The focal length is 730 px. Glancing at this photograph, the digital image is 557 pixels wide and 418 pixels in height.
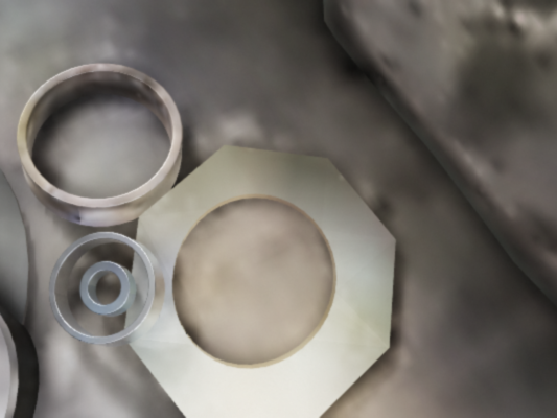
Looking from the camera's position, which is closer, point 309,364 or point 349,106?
point 309,364

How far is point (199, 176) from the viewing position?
0.243 m

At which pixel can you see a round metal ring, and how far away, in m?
(54,297), 0.229 m

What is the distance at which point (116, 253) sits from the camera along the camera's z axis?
0.799 ft

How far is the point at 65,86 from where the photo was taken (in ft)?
0.819

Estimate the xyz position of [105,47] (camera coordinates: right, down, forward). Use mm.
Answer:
(-64, -59, 266)

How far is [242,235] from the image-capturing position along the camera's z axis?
252 mm

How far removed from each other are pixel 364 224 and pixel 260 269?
0.039 meters

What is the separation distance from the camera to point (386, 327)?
0.244 m

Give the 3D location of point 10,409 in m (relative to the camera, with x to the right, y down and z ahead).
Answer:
(-0.073, 0.055, 0.197)

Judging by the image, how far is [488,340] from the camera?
0.827 feet

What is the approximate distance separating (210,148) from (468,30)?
10.0 centimetres

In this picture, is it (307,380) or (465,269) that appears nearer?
(307,380)

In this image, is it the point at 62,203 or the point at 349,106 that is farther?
the point at 349,106

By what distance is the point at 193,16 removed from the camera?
0.275m

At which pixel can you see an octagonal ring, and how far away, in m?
(369,248), 0.251 m

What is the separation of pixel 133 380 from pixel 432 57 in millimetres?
139

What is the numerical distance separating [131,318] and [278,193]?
0.064 m

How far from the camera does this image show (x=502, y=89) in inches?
8.13
